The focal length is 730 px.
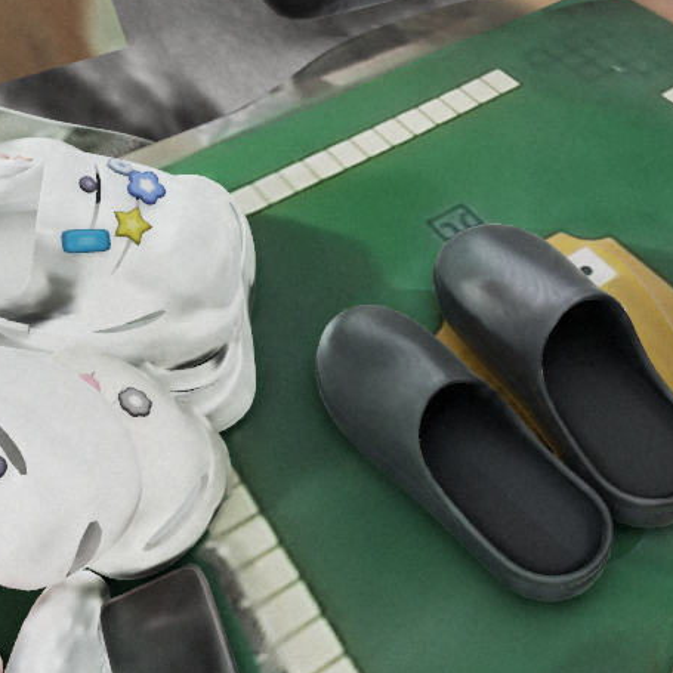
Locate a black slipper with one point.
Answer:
(549,364)

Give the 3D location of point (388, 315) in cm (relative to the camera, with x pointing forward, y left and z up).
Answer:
(59.7, -4.3, 1.7)

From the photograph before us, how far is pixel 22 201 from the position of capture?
0.584 m

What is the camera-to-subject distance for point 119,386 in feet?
1.787

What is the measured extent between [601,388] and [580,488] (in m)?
0.094

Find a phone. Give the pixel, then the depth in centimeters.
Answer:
[147,650], 50.1 centimeters

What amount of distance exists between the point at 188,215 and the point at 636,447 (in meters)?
0.377

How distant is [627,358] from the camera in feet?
1.876

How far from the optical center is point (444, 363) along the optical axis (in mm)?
528

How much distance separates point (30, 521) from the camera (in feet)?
1.383

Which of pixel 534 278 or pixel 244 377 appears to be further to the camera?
pixel 244 377

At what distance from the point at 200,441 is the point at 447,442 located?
186mm

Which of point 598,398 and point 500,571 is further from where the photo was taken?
point 598,398

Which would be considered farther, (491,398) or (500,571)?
(491,398)

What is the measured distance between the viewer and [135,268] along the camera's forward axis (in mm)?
526

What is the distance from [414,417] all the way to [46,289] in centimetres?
26.9

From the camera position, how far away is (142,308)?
0.537 m

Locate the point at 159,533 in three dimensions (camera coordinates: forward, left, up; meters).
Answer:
(0.531, 0.128, -0.142)

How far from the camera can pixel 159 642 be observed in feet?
1.650
